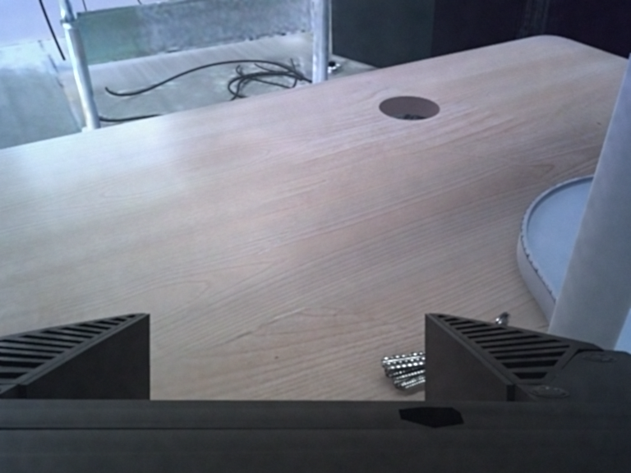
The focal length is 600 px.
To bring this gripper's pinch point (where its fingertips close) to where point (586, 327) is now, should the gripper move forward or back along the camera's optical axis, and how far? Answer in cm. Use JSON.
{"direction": "forward", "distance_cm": 2.2}

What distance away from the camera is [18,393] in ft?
0.287

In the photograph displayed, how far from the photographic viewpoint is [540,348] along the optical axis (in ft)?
0.369

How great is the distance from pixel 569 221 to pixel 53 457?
1.139 ft

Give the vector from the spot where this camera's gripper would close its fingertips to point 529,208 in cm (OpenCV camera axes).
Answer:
(12.8, -4.9, 17.8)

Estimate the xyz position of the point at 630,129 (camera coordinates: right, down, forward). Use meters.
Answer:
(0.078, -0.027, 0.148)

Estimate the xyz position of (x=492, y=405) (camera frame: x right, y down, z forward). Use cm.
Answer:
(0.8, 0.8, 2.8)

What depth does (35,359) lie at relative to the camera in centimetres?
10.3

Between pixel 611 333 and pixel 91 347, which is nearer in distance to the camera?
pixel 91 347

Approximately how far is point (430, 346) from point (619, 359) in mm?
48

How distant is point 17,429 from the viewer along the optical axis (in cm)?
2.4

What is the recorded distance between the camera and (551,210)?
0.342 m

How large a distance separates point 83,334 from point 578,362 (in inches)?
3.77

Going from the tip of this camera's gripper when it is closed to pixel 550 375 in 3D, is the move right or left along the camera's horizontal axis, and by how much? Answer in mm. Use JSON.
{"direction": "right", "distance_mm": 43}

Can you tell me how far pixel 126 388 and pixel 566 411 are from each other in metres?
0.123

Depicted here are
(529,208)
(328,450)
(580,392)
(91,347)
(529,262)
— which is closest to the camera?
(328,450)

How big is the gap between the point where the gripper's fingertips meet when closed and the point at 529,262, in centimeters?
18.4

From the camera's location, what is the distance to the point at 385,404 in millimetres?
28

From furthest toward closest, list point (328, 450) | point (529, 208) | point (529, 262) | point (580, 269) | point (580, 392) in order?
point (529, 208)
point (529, 262)
point (580, 269)
point (580, 392)
point (328, 450)

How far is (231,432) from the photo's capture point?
0.078ft

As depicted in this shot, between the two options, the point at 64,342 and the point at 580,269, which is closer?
the point at 64,342

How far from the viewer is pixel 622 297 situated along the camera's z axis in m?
0.174

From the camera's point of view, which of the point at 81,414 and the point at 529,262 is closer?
the point at 81,414

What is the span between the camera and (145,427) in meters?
0.024

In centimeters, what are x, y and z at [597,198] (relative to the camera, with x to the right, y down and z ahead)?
(7.7, -1.0, 16.3)
